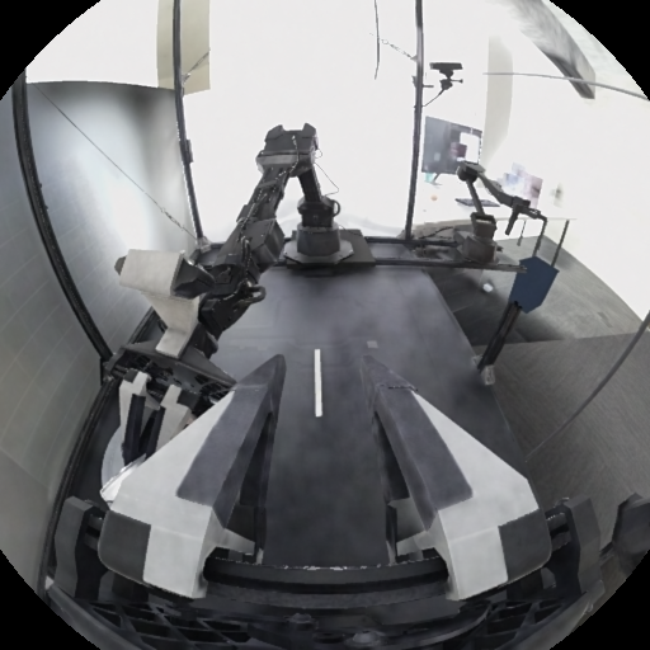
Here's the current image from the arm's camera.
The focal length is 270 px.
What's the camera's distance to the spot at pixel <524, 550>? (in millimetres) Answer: The spot at pixel <524, 550> sits about 31 millimetres away.
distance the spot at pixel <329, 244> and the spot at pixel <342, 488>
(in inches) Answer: Estimated: 23.6 inches.
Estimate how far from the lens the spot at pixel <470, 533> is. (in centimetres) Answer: Somewhere near 3.7 centimetres.
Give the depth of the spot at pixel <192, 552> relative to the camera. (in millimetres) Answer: The spot at pixel <192, 552> sits about 34 millimetres away.
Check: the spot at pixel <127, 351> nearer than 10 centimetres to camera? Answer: no
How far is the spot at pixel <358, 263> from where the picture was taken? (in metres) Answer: Close to 0.738 metres.
